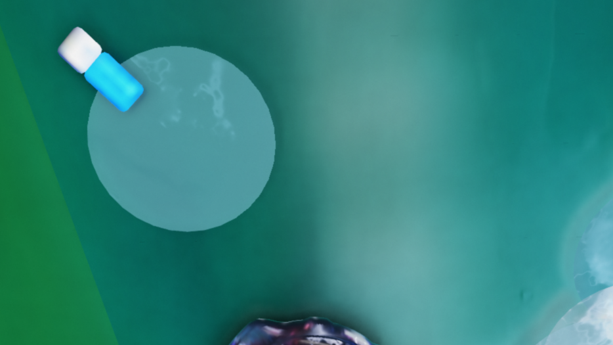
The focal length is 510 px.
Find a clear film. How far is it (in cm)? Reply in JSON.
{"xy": [178, 163], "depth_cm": 12.1}
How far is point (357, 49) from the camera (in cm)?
11.4
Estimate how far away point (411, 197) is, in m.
0.13
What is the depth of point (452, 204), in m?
0.13
